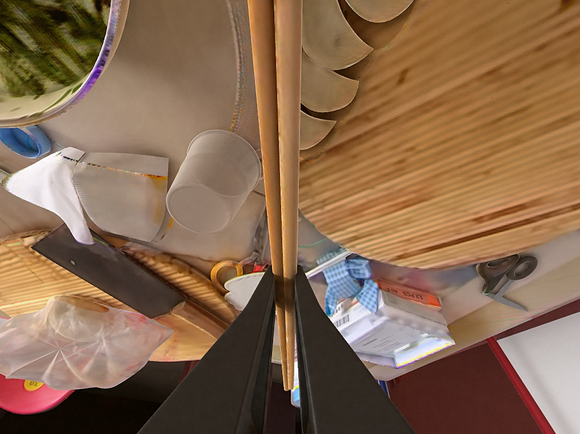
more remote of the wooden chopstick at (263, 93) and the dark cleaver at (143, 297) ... dark cleaver
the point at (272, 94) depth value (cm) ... 6.1
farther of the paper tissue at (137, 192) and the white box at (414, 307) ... white box
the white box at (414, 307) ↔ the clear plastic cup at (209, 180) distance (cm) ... 33.2
